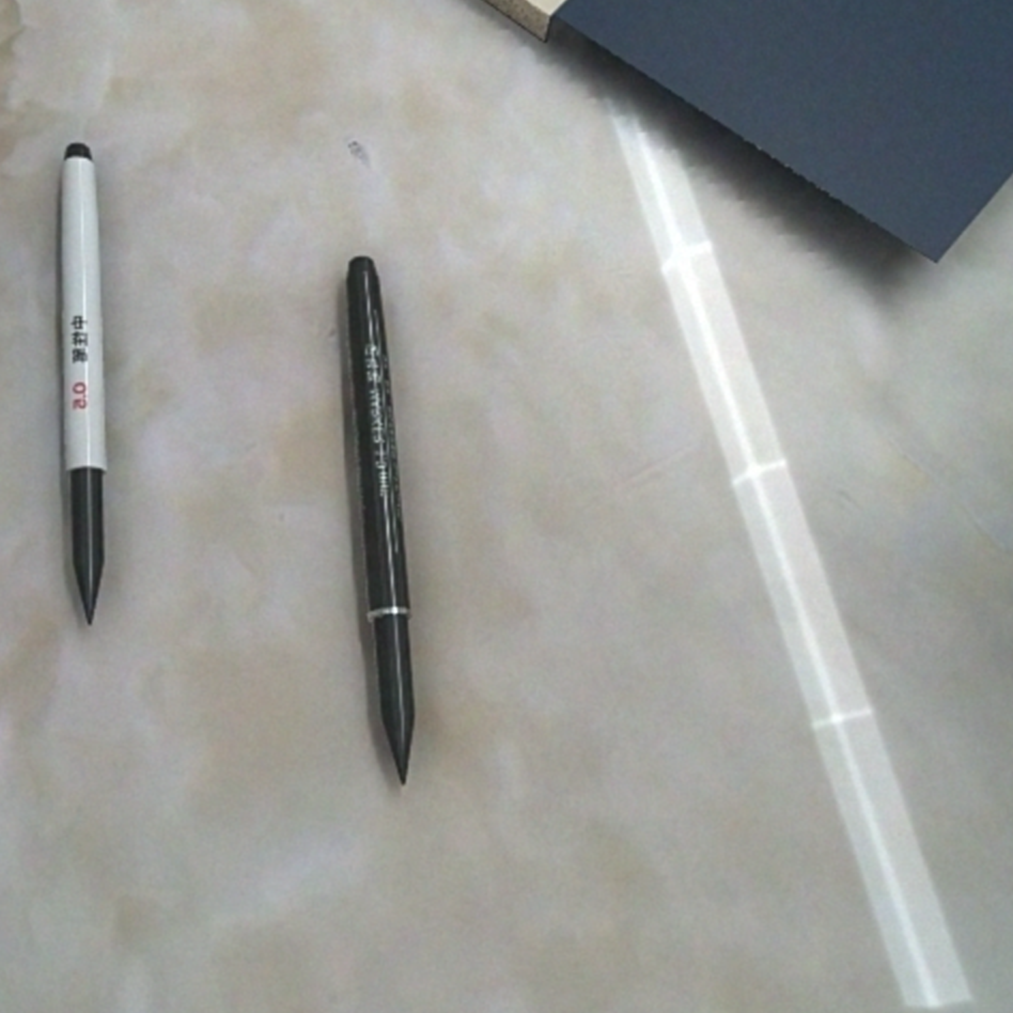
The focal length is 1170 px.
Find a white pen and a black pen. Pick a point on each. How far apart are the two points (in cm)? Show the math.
White pen: pixel (78, 413), depth ≈ 29.8 cm
Black pen: pixel (387, 642), depth ≈ 27.8 cm
Difference in the image plane ≈ 9.6 cm
Depth difference = 29.8 − 27.8 = 2.0 cm
Distance = √(difference in the image plane² + depth difference²) = √(9.6² + 2.0²) = 9.8 cm
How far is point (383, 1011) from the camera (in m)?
0.262
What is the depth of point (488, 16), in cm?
34.5
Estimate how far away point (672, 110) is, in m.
0.333
